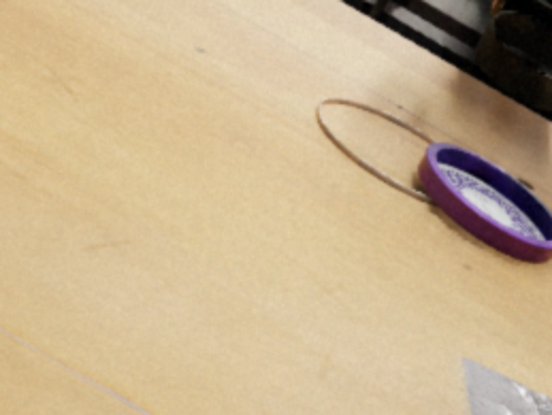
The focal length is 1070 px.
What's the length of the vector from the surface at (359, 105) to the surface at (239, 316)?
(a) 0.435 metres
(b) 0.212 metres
(b) 0.212 metres
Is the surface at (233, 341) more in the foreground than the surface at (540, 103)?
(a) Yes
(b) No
(a) Yes
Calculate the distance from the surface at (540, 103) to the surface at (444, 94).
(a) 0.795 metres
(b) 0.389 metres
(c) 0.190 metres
(c) 0.190 metres
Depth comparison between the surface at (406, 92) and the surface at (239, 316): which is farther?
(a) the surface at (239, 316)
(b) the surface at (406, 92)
(b) the surface at (406, 92)
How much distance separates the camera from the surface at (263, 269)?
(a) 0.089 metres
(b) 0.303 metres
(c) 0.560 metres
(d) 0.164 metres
(b) 0.303 metres
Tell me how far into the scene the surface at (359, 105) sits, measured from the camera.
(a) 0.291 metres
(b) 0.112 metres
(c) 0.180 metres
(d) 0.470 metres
(d) 0.470 metres
